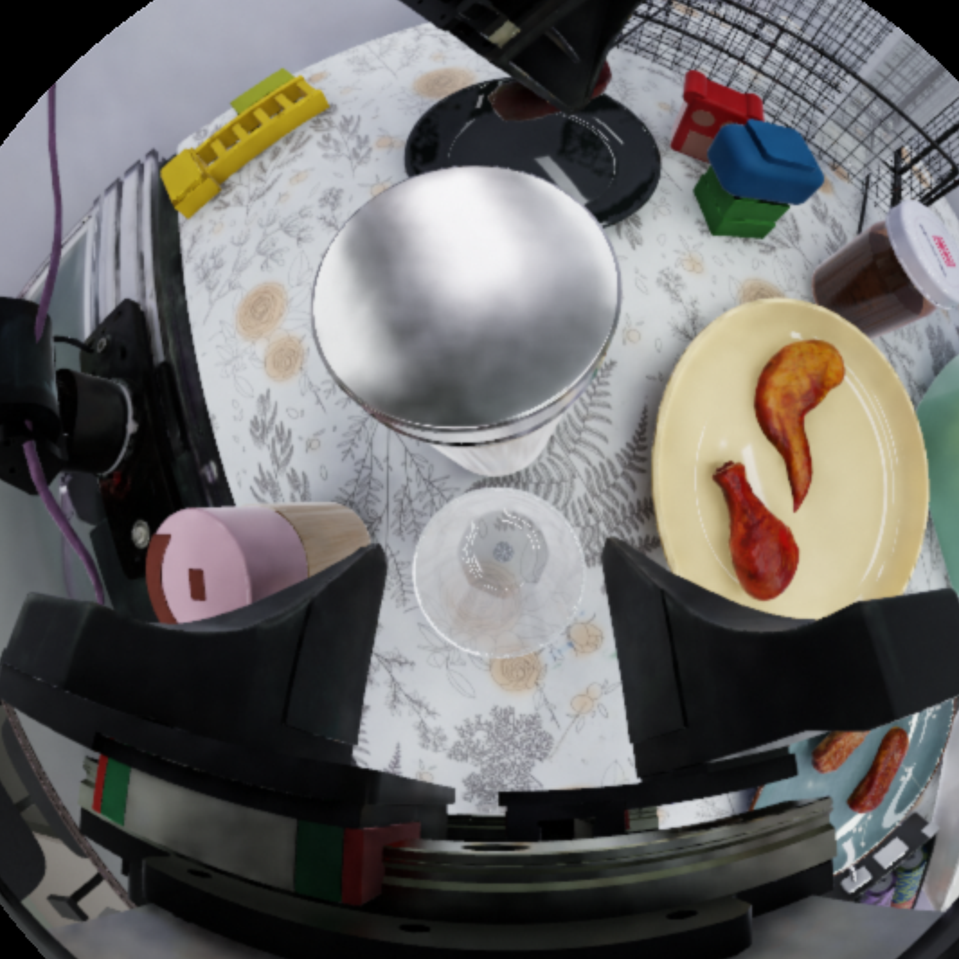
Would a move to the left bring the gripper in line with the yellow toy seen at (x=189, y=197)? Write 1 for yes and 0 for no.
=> 1
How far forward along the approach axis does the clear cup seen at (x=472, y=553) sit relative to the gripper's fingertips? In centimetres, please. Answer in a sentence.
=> In the gripper's forward direction, the gap from the tips to the clear cup seen at (x=472, y=553) measures 3.2 cm.
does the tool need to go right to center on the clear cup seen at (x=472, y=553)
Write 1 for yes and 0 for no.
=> 0
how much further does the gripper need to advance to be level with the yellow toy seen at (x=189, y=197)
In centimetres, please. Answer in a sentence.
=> Measured along the approach axis, the fingertips are short of the yellow toy seen at (x=189, y=197) by 22.4 cm.
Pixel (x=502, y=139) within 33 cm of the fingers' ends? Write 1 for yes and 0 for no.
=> 1
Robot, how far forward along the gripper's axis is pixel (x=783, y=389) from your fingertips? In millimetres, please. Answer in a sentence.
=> The gripper's remaining advance to be level with pixel (x=783, y=389) is 88 mm.
